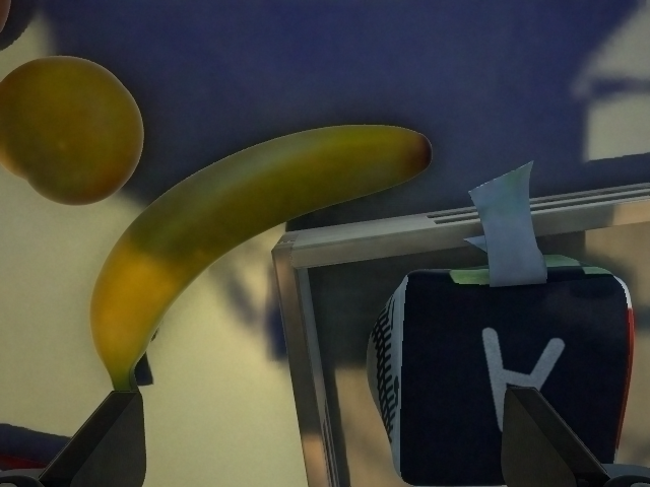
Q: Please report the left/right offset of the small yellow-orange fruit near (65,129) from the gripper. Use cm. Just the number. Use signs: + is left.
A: 9.5
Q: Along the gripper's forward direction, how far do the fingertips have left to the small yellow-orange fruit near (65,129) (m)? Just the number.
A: 0.084
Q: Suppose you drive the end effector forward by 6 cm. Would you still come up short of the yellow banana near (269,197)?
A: Yes.
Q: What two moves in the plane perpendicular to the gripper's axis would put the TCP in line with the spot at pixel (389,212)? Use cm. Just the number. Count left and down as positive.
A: (-3.0, -3.3)
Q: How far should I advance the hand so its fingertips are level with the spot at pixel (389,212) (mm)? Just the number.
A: 135
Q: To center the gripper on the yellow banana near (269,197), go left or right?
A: left
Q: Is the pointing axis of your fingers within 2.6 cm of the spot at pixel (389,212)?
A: No.
